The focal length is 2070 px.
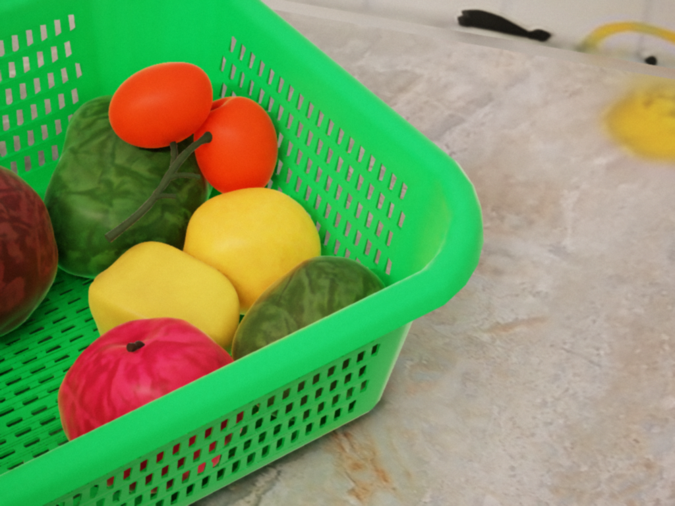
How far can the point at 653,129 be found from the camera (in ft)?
3.379

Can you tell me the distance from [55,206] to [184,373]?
14.0cm

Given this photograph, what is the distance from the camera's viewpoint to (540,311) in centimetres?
92.7

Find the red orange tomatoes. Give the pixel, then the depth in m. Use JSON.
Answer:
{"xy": [140, 112], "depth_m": 0.878}

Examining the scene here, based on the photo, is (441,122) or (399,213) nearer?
(399,213)

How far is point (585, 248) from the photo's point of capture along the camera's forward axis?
96.1 centimetres

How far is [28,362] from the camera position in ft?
2.890

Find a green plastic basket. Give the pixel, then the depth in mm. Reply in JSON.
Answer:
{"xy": [202, 39], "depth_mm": 944}

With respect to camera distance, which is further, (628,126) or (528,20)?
(528,20)

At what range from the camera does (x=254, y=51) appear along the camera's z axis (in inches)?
36.11

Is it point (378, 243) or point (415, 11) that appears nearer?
point (378, 243)

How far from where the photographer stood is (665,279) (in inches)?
37.27

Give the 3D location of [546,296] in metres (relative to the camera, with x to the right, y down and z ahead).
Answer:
(0.094, 0.019, 0.935)

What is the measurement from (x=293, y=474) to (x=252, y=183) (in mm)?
136

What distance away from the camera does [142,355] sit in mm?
791

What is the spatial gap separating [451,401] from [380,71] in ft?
0.770

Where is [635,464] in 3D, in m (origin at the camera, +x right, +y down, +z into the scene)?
(0.123, 0.088, 0.860)

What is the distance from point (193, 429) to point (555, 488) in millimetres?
181

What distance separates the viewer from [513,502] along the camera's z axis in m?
0.841
